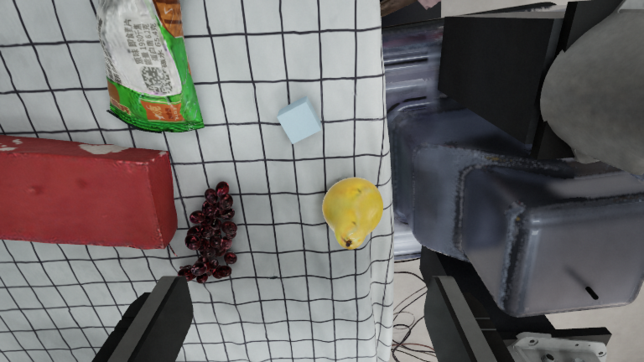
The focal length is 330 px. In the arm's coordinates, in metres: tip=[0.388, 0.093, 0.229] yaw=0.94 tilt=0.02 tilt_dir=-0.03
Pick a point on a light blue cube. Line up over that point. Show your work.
Light blue cube: pixel (294, 117)
Spot straight below the gripper: (314, 103)
Offset right in the picture ≈ -0.020 m
Offset up in the picture ≈ -0.008 m
Picture right, in the arm's axes = (cos(yaw), sin(yaw)) = (cos(0.94), sin(0.94)) = (0.590, 0.808)
Picture up, in the arm's axes = (-sin(yaw), cos(yaw)) = (-0.808, 0.590)
Move = offset right * picture right + offset up * picture up = -0.020 * (0.590, 0.808) + (-0.008) * (-0.808, 0.590) = (-0.005, -0.021) m
Goal = tip + move = (0.388, 0.093) + (-0.005, -0.021) = (0.383, 0.072) m
Length of the move = sqrt((-0.005)^2 + (-0.021)^2) = 0.022 m
Already lined up (within 0.02 m)? 0.022 >= 0.02, so no
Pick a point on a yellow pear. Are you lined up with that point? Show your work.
Yellow pear: pixel (364, 207)
Spot straight below the gripper: (314, 103)
Offset right in the picture ≈ 0.055 m
Offset up in the picture ≈ -0.105 m
Picture right, in the arm's axes = (cos(yaw), sin(yaw)) = (cos(0.94), sin(0.94)) = (0.590, 0.808)
Picture up, in the arm's axes = (-sin(yaw), cos(yaw)) = (-0.808, 0.590)
Move = offset right * picture right + offset up * picture up = 0.055 * (0.590, 0.808) + (-0.105) * (-0.808, 0.590) = (0.117, -0.018) m
Goal = tip + move = (0.388, 0.093) + (0.117, -0.018) = (0.505, 0.075) m
Length of the move = sqrt(0.117^2 + (-0.018)^2) = 0.118 m
Lined up (within 0.02 m)? 0.118 >= 0.02, so no
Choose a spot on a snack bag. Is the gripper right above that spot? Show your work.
Snack bag: pixel (148, 28)
Spot straight below the gripper: (314, 103)
Offset right in the picture ≈ -0.147 m
Offset up in the picture ≈ 0.079 m
Picture right, in the arm's axes = (cos(yaw), sin(yaw)) = (cos(0.94), sin(0.94)) = (0.590, 0.808)
Picture up, in the arm's axes = (-sin(yaw), cos(yaw)) = (-0.808, 0.590)
Move = offset right * picture right + offset up * picture up = -0.147 * (0.590, 0.808) + 0.079 * (-0.808, 0.590) = (-0.151, -0.072) m
Goal = tip + move = (0.388, 0.093) + (-0.151, -0.072) = (0.237, 0.021) m
Length of the move = sqrt((-0.151)^2 + (-0.072)^2) = 0.167 m
Lined up (within 0.02 m)? 0.167 >= 0.02, so no
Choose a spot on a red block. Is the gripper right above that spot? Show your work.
Red block: pixel (48, 181)
Spot straight below the gripper: (314, 103)
Offset right in the picture ≈ -0.297 m
Offset up in the picture ≈ -0.075 m
Picture right, in the arm's axes = (cos(yaw), sin(yaw)) = (cos(0.94), sin(0.94)) = (0.590, 0.808)
Picture up, in the arm's axes = (-sin(yaw), cos(yaw)) = (-0.808, 0.590)
Move = offset right * picture right + offset up * picture up = -0.297 * (0.590, 0.808) + (-0.075) * (-0.808, 0.590) = (-0.115, -0.284) m
Goal = tip + move = (0.388, 0.093) + (-0.115, -0.284) = (0.273, -0.191) m
Length of the move = sqrt((-0.115)^2 + (-0.284)^2) = 0.306 m
Lined up (within 0.02 m)? 0.306 >= 0.02, so no
